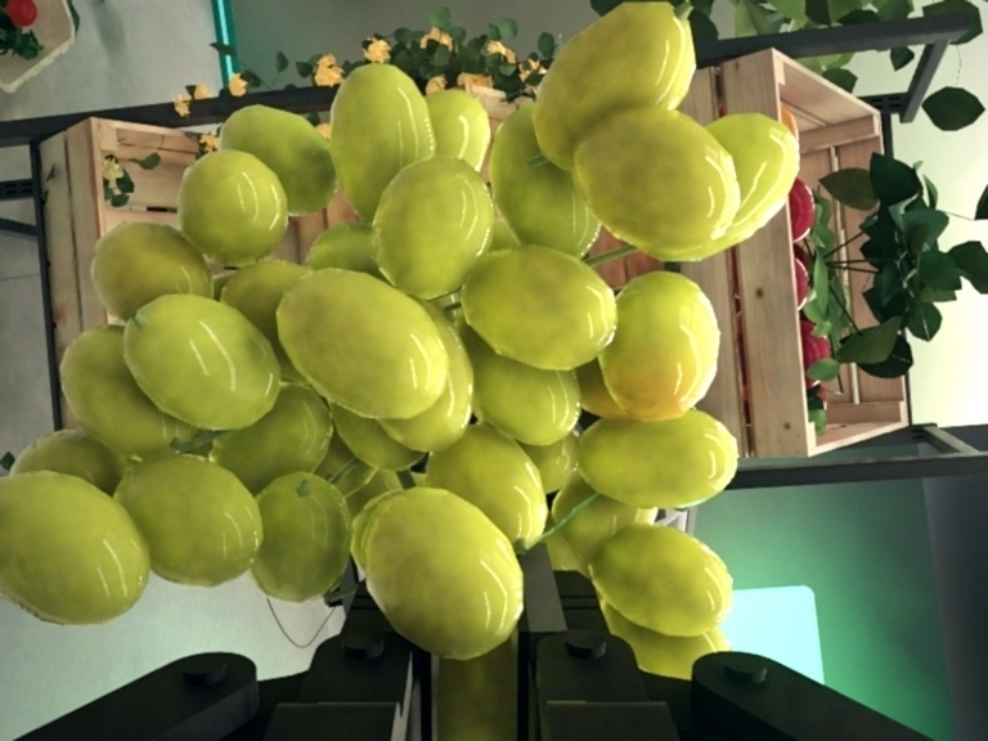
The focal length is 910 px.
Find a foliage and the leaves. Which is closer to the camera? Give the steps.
Foliage: pixel (908, 261), depth ≈ 108.9 cm
Leaves: pixel (22, 45), depth ≈ 159.7 cm
Compare the depths: 108.9 < 159.7
Closer: foliage
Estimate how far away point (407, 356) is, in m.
0.123
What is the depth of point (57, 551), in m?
0.121
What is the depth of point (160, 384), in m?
0.132
